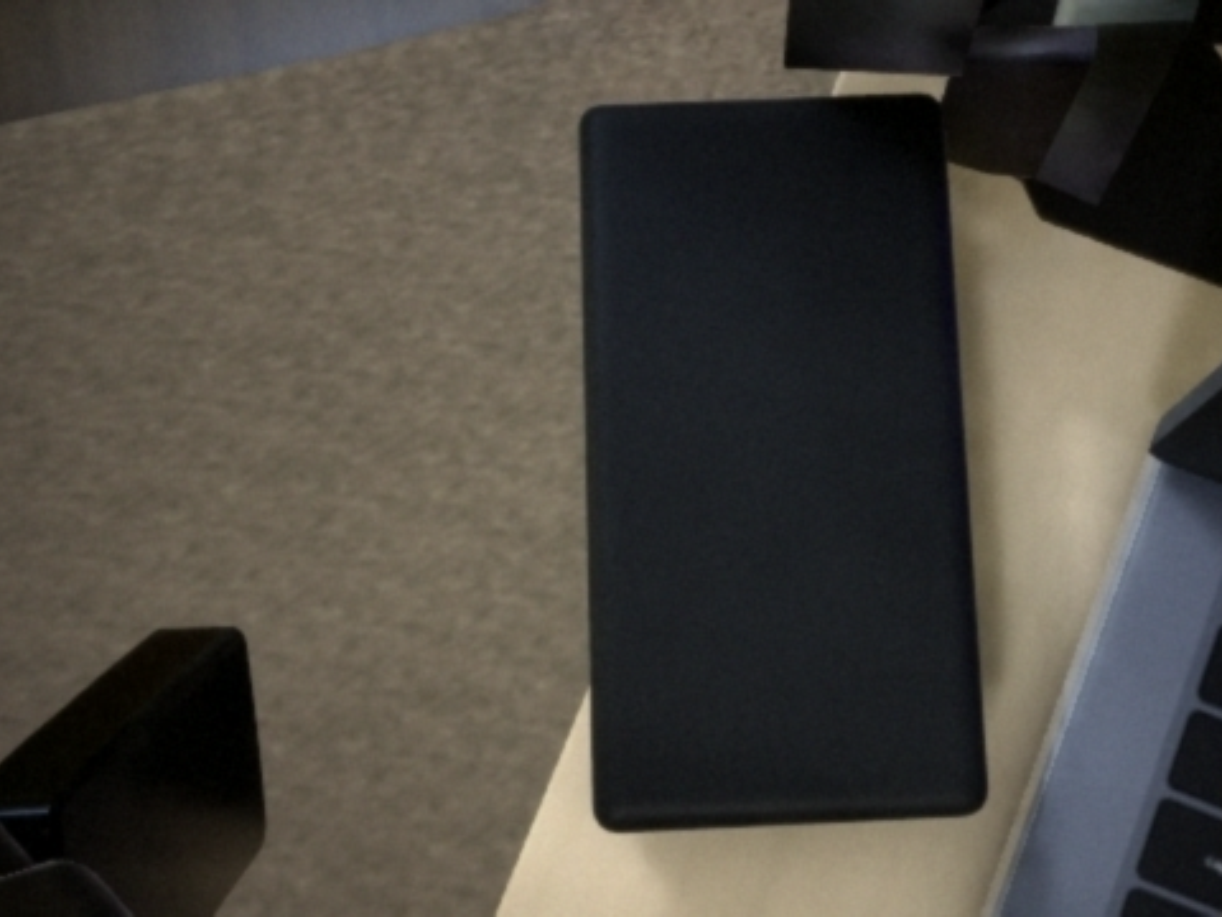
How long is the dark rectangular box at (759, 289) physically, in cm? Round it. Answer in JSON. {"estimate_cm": 14}
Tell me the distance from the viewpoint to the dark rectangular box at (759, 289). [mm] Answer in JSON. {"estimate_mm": 314}
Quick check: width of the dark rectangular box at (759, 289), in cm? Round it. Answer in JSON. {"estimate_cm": 7}
